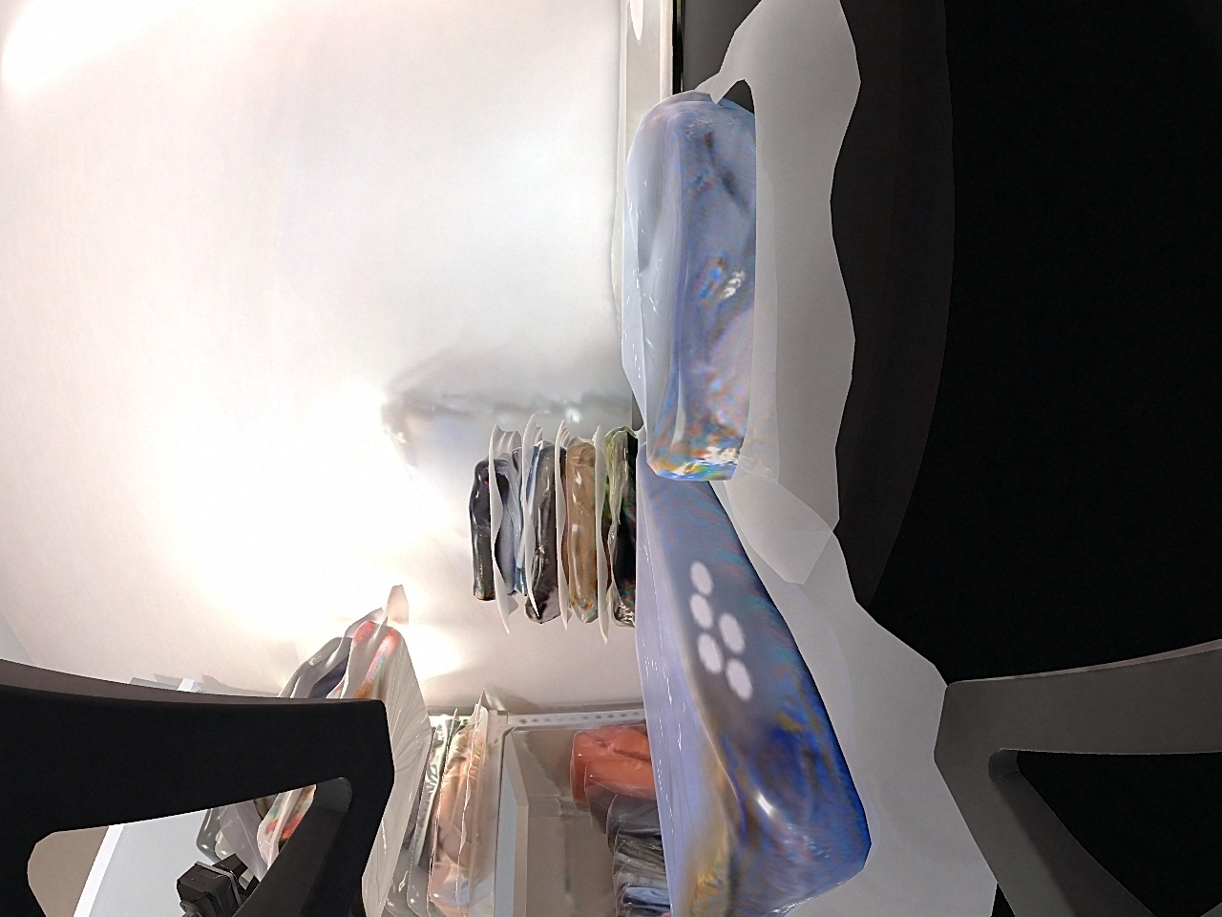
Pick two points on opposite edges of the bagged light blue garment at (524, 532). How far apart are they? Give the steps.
Physical size ≈ 17.3 cm
Endpoints: (523, 593), (527, 424)
Size in the image = √((527 − 523)² + (593 − 424)²) = 169 px
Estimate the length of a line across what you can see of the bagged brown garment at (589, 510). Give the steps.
Physical size ≈ 17.5 cm
Endpoints: (588, 439), (591, 621)
Size in the image = √((591 − 588)² + (621 − 439)²) = 182 px
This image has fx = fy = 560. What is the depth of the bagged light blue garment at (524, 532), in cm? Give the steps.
Depth = focal length × physical size / size in the image = 560 × 17.3 / 169 = 57.3 cm
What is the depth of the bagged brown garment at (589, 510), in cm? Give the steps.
Depth = focal length × physical size / size in the image = 560 × 17.5 / 182 = 53.8 cm
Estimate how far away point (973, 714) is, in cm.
6.3
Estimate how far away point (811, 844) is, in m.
0.093
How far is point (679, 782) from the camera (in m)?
0.181
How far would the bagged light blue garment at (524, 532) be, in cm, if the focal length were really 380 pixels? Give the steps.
Depth = focal length × physical size / size in the image = 380 × 17.3 / 169 = 38.9 cm
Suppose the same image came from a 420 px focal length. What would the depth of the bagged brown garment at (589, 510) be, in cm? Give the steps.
Depth = focal length × physical size / size in the image = 420 × 17.5 / 182 = 40.4 cm
